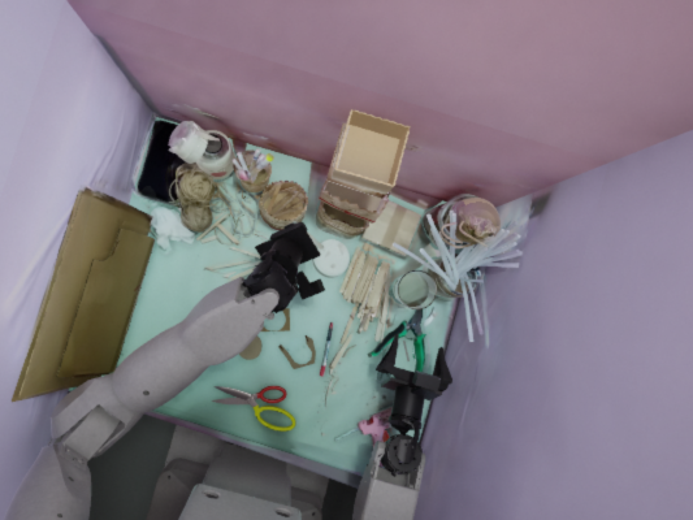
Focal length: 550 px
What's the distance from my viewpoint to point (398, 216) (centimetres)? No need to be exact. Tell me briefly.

124cm or so.

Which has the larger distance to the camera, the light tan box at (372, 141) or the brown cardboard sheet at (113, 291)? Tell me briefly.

The brown cardboard sheet, I'd say.

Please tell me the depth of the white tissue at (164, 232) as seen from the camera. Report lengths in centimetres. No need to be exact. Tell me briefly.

119cm or so.

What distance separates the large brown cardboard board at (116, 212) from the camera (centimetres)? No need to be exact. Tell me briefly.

The depth is 104cm.

